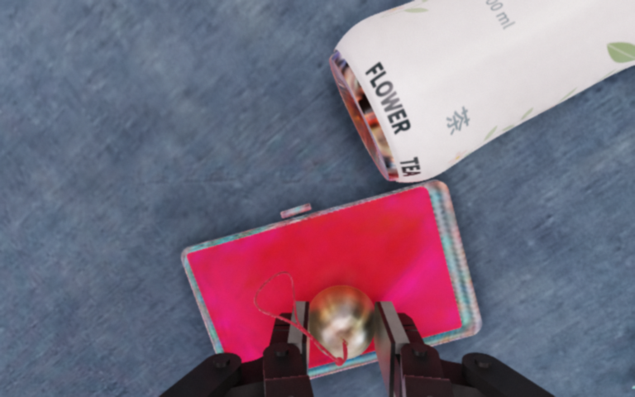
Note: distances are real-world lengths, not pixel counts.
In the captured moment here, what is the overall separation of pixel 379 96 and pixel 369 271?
9.3cm

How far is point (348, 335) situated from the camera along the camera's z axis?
162mm

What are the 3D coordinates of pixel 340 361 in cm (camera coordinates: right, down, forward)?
(0.8, 5.7, 14.1)

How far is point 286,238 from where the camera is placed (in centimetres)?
18.7

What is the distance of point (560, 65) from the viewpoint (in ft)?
0.41

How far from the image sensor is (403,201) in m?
0.18

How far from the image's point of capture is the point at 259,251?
188mm

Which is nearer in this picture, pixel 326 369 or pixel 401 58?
pixel 401 58

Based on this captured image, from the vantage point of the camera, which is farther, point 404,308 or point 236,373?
point 404,308

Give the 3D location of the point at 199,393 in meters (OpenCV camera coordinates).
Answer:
(-0.032, 0.054, 0.111)

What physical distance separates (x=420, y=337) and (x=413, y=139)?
0.07 meters

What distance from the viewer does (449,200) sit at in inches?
7.24

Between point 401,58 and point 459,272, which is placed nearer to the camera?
point 401,58

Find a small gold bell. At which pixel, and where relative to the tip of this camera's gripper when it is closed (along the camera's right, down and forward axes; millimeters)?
(343,328), offset (0, -3, -9)

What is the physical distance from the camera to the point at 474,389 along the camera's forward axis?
0.12 m

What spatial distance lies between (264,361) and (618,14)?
15.2 cm

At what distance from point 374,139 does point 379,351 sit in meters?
0.09

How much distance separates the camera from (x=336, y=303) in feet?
0.55
